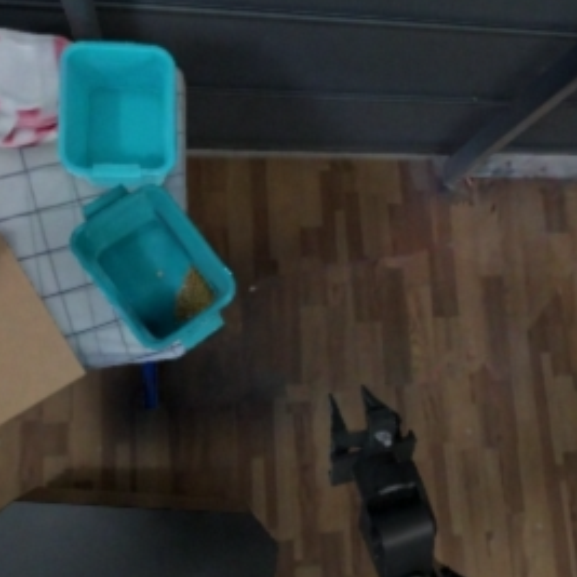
<question>Give me the range from the camera to point x=333, y=562.
[a] 0.5 ft [b] 5.5 ft [c] 2.5 ft [d] 1.1 ft</question>
<answer>[b] 5.5 ft</answer>
<question>Depth reading at point x=154, y=461?
[a] 9.3 ft [b] 5.4 ft</question>
<answer>[b] 5.4 ft</answer>
<question>Could you tell me how far apart the teal plastic bin at pixel x=119, y=128 and point x=126, y=495 really are?
[a] 3.0 ft [b] 6.5 ft [c] 14.3 ft</question>
<answer>[a] 3.0 ft</answer>
<question>If I drew a straight line from point x=27, y=467 to the brown cardboard sheet at pixel x=18, y=366, how long would it be?
[a] 4.3 ft [b] 2.6 ft [c] 1.6 ft [d] 1.0 ft</question>
<answer>[b] 2.6 ft</answer>
